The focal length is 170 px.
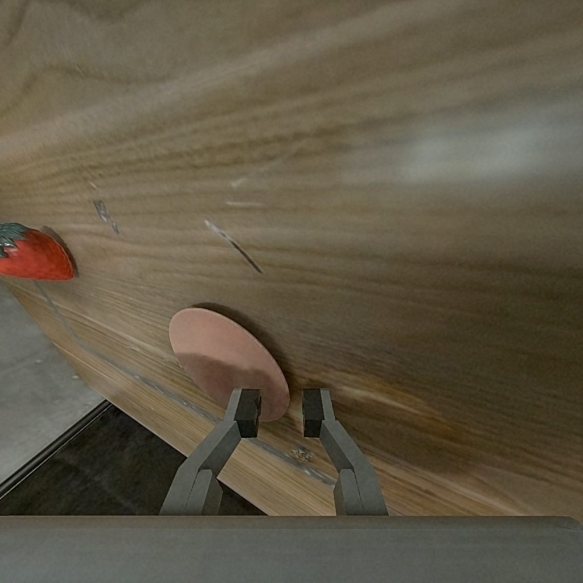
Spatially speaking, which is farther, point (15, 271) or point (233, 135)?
point (15, 271)

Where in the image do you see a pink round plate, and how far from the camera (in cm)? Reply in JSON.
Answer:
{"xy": [222, 341], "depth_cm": 11.4}

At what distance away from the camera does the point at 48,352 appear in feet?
1.35

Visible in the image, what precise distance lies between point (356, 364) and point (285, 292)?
0.165ft

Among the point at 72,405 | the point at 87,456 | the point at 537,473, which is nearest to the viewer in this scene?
the point at 537,473

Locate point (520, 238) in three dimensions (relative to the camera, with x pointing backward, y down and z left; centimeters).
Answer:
(-4.6, -1.4, -6.2)

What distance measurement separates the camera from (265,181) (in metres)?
0.07

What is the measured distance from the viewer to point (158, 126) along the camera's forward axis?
0.237 ft

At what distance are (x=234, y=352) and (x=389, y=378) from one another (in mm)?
92

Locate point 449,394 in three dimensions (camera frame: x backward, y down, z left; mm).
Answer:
(-72, 44, -67)

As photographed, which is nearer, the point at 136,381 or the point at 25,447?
the point at 136,381

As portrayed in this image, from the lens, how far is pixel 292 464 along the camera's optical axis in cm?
16.5

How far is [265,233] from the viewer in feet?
0.24

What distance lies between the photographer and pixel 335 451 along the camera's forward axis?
76 millimetres

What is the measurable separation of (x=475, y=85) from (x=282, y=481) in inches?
12.33

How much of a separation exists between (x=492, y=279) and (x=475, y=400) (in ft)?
0.17

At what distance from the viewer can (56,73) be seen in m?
0.08

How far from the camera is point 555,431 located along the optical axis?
0.06 meters
